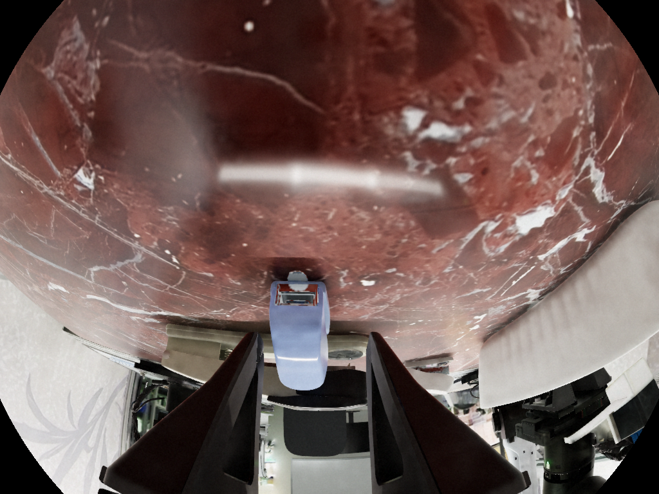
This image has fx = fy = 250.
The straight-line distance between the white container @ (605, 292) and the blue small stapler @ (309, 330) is 163 mm.
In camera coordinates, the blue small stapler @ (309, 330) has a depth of 90 mm.
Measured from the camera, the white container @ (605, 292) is 76 mm away.
